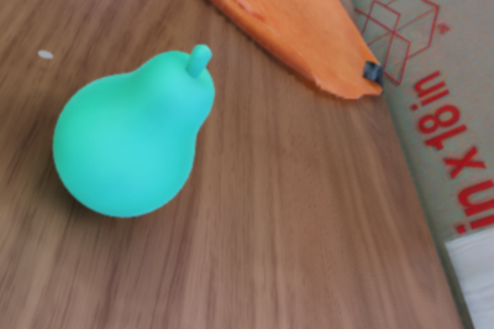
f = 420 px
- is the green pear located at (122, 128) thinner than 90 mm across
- yes
